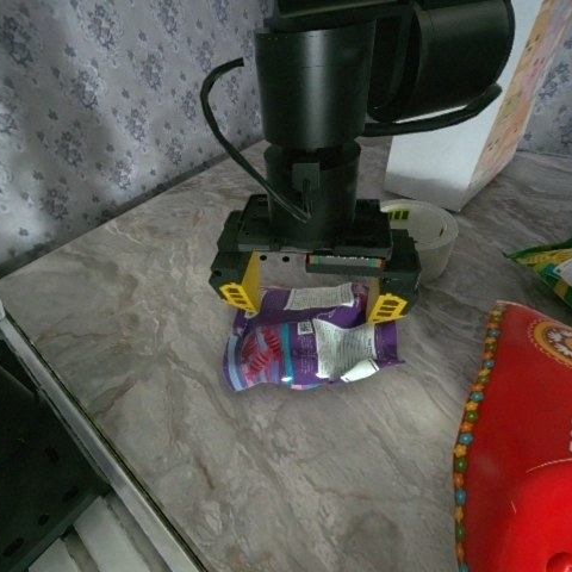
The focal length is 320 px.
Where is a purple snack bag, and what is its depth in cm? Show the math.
Position in the image: (290, 356)
Edge pixels: (227, 340), (396, 331)
Size in the image = sqrt((396 - 227)^2 + (340 - 331)^2) = 169 px
Real size ≈ 14.5 cm
Depth = focal length * real size / size in the image = 320 * 14.5 / 169 = 27.5 cm
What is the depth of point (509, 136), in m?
0.412
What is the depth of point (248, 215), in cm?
23.9
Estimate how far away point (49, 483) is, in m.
0.215
